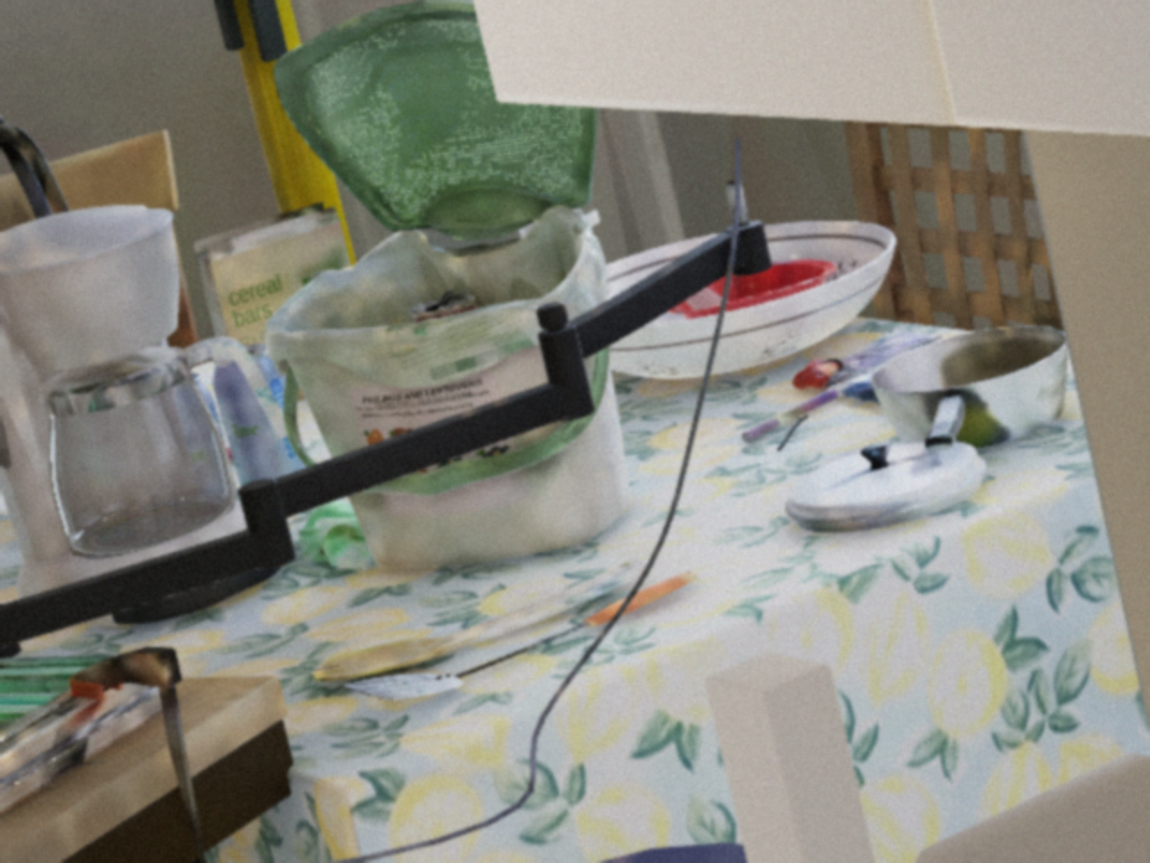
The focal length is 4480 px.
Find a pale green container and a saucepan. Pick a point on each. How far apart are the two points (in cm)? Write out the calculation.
Pale green container: at (331, 319), depth ≈ 365.8 cm
Saucepan: at (967, 401), depth ≈ 354.7 cm
Difference across the image ≈ 51.4 cm
Depth difference = 365.8 − 354.7 = 11.1 cm
Distance = √(difference across the image² + depth difference²) = √(51.4² + 11.1²) = 52.6 cm
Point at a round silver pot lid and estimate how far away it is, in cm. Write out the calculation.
Position in the image: (856, 506)
Edges: (785, 508), (982, 459)
Apparent span = √((982 − 785)² + (508 − 459)²) = 203 px
Real span ≈ 15.7 cm
Distance = focal length × real span / apparent span = 4480 × 15.7 / 203 = 346.5 cm
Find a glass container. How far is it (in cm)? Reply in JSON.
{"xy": [123, 414], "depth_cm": 364.7}
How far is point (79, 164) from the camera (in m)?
4.87
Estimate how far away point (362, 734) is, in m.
3.24
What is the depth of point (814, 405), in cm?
380.2
